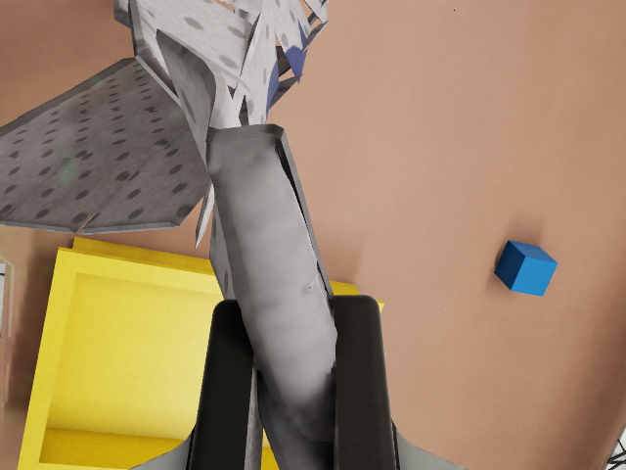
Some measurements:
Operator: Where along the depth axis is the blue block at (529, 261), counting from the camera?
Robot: 908 mm.
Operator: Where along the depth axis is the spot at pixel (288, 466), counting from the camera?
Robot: 97 mm.
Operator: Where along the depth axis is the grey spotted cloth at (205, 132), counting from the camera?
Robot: 169 mm.
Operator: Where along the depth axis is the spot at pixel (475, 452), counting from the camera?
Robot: 1100 mm.
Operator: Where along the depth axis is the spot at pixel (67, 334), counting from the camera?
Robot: 861 mm.
